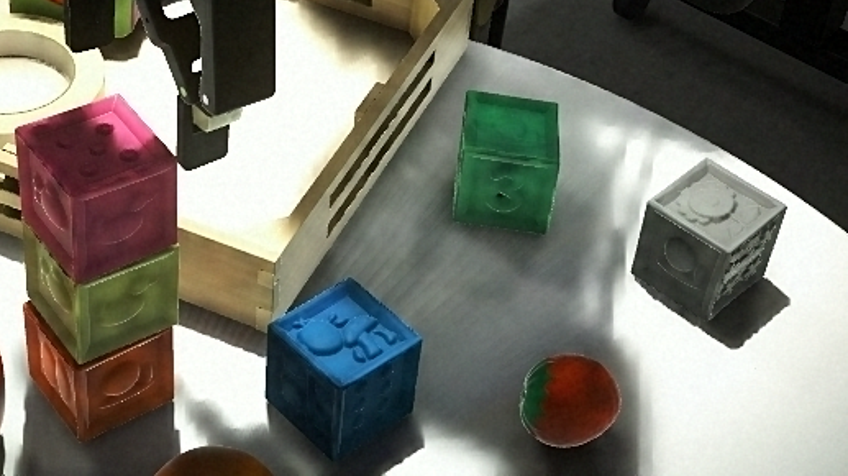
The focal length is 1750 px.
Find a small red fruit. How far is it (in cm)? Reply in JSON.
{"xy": [560, 384], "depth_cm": 82.9}
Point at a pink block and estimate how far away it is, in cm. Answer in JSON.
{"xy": [84, 171], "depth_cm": 74.9}
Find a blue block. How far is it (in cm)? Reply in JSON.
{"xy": [360, 348], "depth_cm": 82.7}
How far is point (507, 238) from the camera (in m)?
0.964
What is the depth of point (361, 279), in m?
0.933
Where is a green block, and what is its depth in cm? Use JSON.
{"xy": [527, 168], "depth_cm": 94.3}
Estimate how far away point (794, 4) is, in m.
2.189
